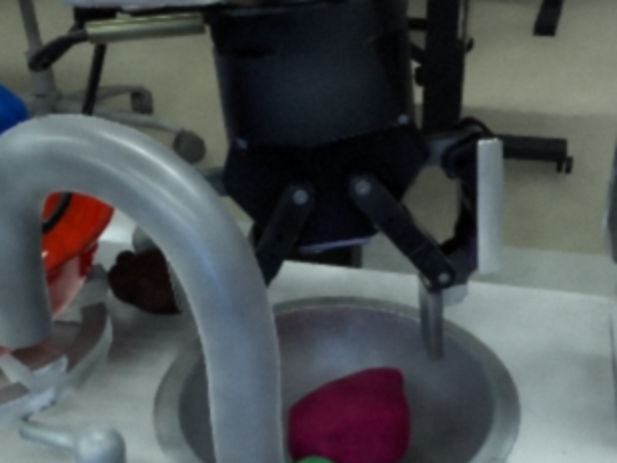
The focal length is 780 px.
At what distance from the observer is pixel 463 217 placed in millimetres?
351

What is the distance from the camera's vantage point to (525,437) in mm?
322

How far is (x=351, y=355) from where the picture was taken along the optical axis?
0.423 meters

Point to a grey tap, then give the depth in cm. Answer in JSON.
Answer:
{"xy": [211, 265], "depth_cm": 18.4}

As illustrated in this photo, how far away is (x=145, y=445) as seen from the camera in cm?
32.5

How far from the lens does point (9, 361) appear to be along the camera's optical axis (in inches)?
13.75

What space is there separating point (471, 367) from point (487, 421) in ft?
0.110

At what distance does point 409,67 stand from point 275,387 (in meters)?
0.155

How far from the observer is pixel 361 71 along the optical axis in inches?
10.92

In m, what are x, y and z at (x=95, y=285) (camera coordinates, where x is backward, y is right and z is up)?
(-0.403, -0.110, -0.029)

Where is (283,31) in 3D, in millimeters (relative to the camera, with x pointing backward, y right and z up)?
(-269, -8, 66)

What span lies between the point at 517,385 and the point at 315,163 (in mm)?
142

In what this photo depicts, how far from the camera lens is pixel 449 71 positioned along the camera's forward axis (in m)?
1.613

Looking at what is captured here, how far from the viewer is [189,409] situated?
0.366m

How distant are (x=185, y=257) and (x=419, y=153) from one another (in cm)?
15.5
